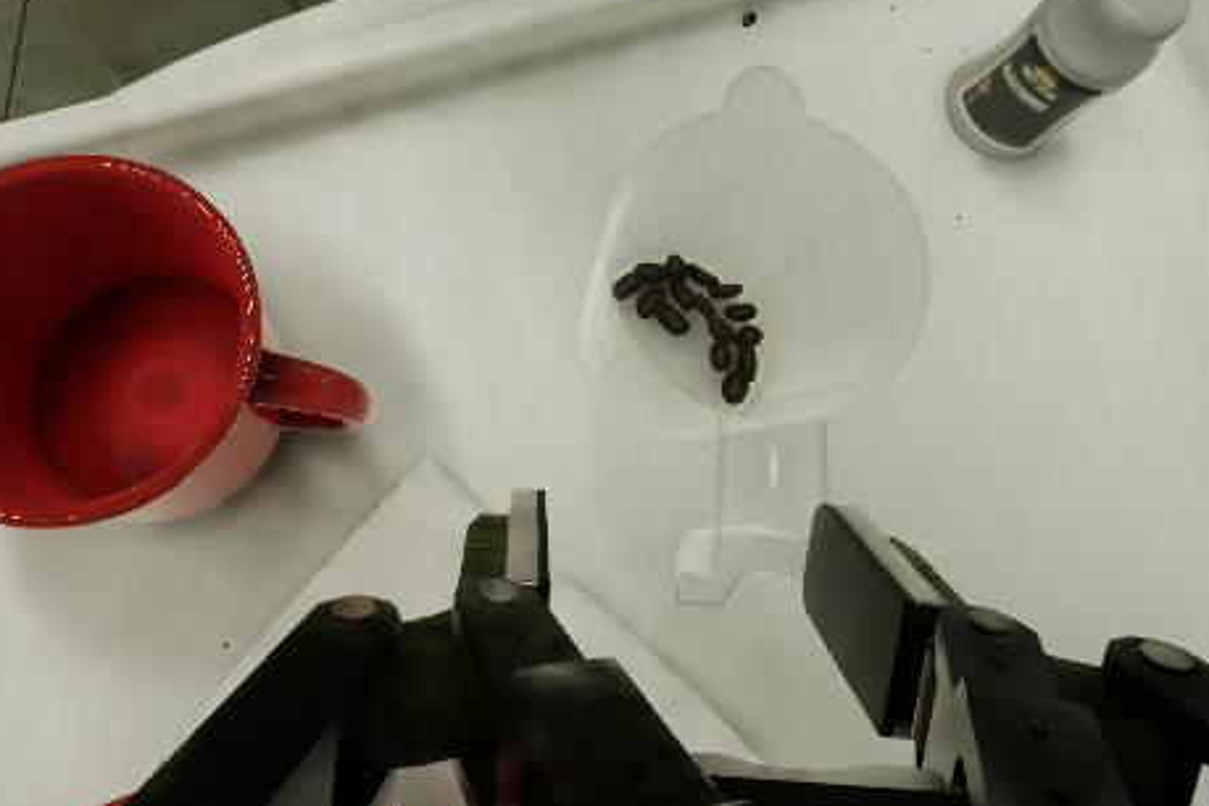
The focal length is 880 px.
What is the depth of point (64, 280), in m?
0.265
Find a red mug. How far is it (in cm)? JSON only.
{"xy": [148, 409], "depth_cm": 27.9}
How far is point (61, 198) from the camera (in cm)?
22.7
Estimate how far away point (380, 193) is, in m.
0.303
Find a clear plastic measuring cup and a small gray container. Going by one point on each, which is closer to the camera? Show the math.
Clear plastic measuring cup: pixel (849, 267), depth ≈ 24.8 cm
Small gray container: pixel (1002, 109), depth ≈ 30.4 cm
Comparison: 24.8 < 30.4
Closer: clear plastic measuring cup
